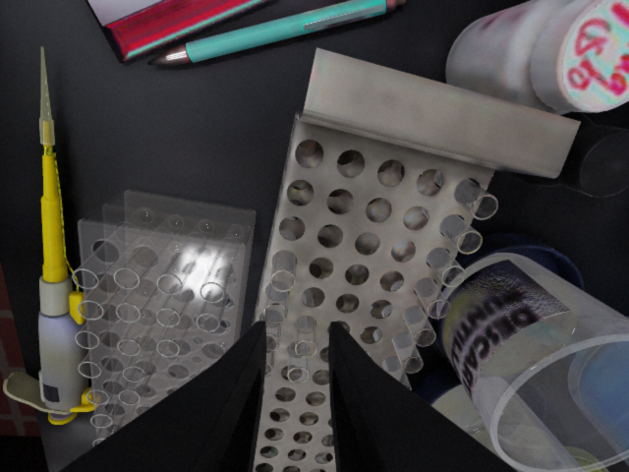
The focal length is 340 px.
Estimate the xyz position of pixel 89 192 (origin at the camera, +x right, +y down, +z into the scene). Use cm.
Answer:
(-14.2, -2.8, 21.7)

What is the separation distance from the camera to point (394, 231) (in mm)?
170

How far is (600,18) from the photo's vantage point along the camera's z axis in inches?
4.40

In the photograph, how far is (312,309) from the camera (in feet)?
0.614

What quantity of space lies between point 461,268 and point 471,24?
0.132 m

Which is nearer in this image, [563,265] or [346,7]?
[346,7]

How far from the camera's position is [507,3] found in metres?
0.185

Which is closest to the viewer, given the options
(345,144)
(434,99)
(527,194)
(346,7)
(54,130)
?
(434,99)

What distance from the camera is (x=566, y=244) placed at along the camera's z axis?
0.815ft

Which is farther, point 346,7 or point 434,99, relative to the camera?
point 346,7

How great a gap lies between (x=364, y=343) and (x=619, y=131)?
0.152 meters

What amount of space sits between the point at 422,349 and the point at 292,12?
0.257m

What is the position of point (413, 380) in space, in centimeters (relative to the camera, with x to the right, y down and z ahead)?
(8.6, 12.5, 29.7)

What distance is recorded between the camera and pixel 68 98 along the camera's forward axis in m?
0.194

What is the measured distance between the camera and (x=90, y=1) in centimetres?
16.4

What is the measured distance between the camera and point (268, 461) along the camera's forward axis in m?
0.238

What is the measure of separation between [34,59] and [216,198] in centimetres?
11.9

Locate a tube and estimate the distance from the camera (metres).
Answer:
(278, 281), 0.164 metres
